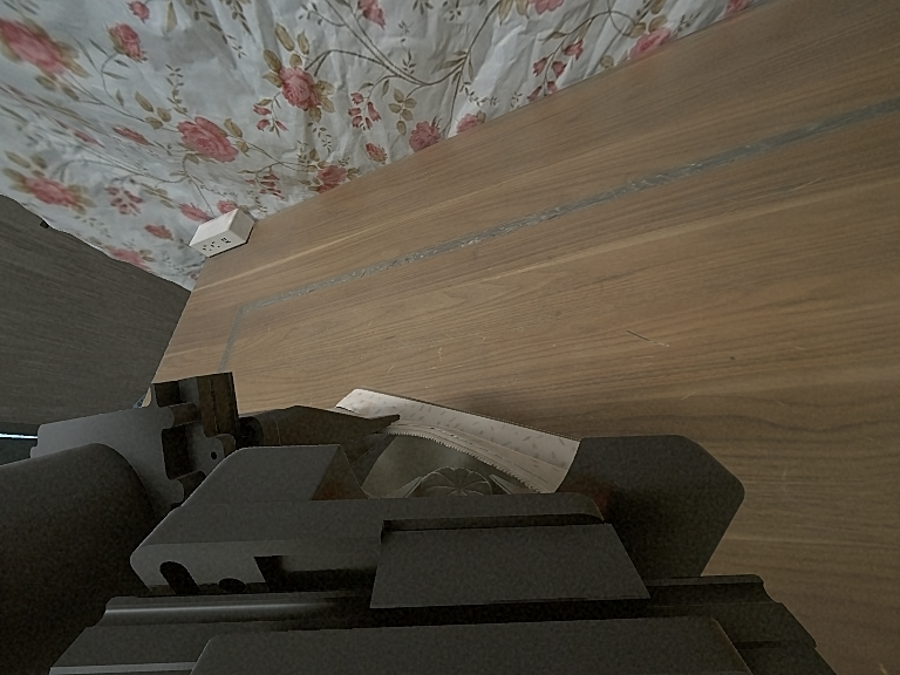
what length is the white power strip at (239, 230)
15.5 cm
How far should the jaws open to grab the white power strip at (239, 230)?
8.3 cm
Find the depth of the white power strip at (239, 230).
66.3 cm
